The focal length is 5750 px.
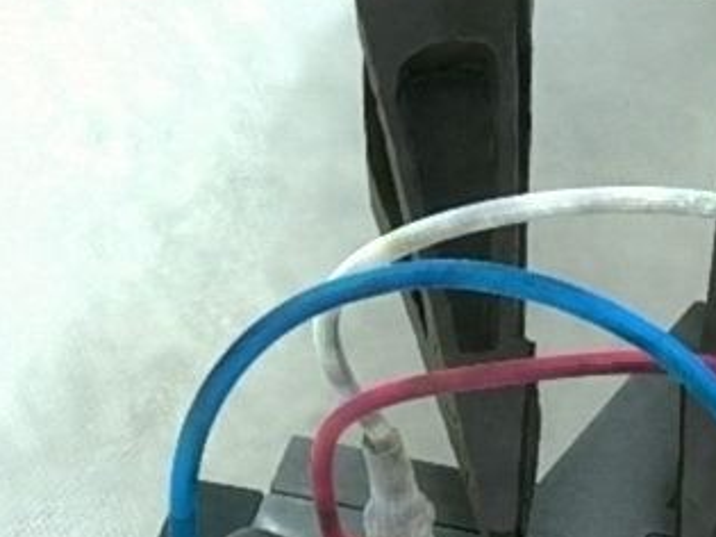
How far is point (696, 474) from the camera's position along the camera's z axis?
2.200 ft

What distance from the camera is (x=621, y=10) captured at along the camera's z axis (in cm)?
89.8

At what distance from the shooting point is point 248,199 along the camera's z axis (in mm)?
865

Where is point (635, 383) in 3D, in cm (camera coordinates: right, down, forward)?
(3.4, 1.4, 70.5)

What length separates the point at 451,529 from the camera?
2.253ft

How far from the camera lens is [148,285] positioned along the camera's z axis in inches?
33.49

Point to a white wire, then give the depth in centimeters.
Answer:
[653,203], 59.4 centimeters

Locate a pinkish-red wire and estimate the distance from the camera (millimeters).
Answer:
(321, 460), 613 millimeters

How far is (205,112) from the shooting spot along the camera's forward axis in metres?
0.880

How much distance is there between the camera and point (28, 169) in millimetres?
870

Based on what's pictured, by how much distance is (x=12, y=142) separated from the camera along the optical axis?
875 millimetres

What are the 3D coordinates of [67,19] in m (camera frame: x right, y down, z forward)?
(-0.045, -0.039, 0.897)
